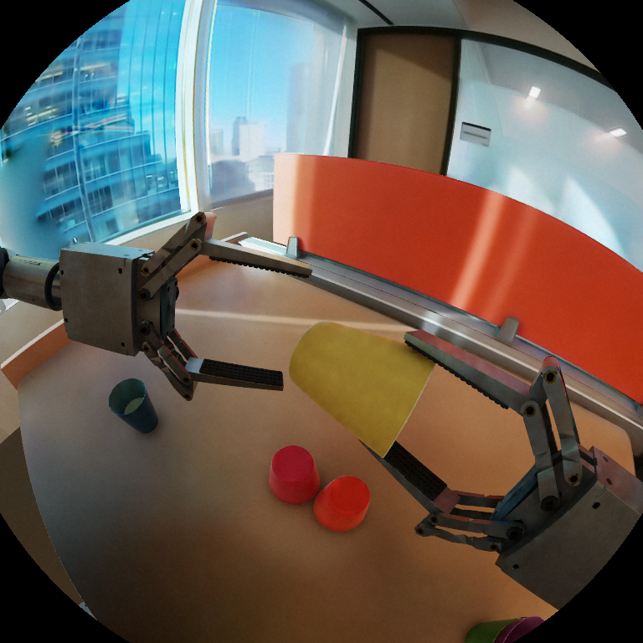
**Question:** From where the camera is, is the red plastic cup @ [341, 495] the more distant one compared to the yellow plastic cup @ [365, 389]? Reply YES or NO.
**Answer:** YES.

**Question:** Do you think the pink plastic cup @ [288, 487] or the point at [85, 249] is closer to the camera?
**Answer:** The point at [85, 249].

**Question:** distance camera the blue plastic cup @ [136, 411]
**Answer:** 0.314 m.

